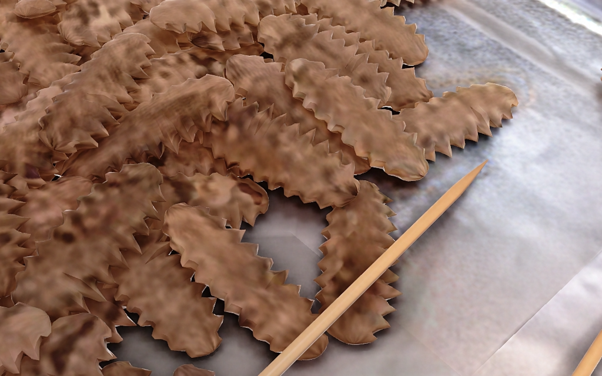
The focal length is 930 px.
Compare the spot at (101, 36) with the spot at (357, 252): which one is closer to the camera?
The spot at (357, 252).
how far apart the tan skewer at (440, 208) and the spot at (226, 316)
Around 5.5 cm.
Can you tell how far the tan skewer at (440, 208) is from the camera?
Around 21.4 cm.
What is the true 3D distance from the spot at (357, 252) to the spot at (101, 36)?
Around 9.6 cm.
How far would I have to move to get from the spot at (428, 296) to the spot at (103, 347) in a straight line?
Around 7.2 cm.
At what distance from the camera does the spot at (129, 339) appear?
Around 20.2 cm.
